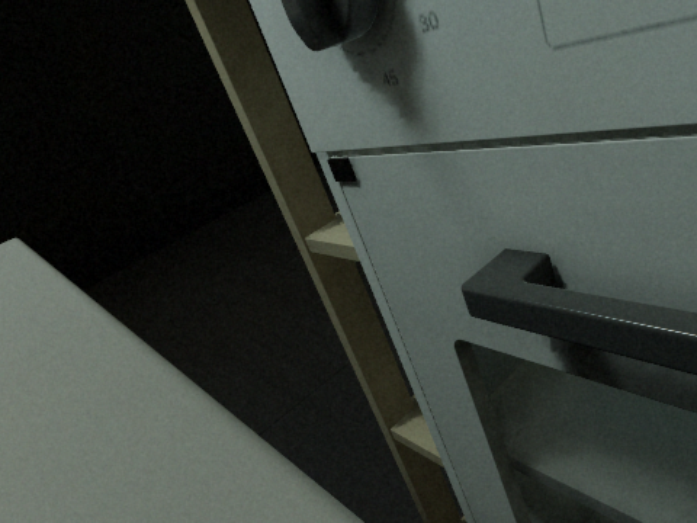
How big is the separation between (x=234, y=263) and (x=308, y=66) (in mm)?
1392

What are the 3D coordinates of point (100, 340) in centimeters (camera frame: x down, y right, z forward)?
(1.8, -5.5, 12.5)

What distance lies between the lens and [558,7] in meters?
0.13

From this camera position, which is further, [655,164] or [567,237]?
[567,237]

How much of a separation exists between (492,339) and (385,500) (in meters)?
0.45

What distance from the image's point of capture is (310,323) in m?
1.07

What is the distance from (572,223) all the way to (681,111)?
1.92 inches

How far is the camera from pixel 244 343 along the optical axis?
43.37 inches

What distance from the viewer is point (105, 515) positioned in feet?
0.23

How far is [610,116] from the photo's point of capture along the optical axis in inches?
5.36

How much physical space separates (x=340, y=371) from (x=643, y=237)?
0.76m

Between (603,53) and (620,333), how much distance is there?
0.235ft

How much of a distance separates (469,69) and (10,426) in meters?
0.15

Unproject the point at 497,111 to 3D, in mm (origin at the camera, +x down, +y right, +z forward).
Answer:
(-47, 46, 164)

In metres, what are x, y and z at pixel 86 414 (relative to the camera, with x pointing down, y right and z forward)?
(0.026, -0.044, 0.095)

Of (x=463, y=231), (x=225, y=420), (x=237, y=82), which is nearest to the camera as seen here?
(x=225, y=420)

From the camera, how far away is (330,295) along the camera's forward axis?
1.207 feet

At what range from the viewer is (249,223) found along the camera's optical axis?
6.343 ft

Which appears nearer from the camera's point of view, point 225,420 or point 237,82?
point 225,420

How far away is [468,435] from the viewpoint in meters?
0.29

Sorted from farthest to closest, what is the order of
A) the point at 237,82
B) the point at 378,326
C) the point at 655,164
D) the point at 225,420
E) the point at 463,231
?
the point at 378,326, the point at 237,82, the point at 463,231, the point at 655,164, the point at 225,420

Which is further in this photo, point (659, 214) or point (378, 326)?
point (378, 326)

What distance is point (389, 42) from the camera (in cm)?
18.5
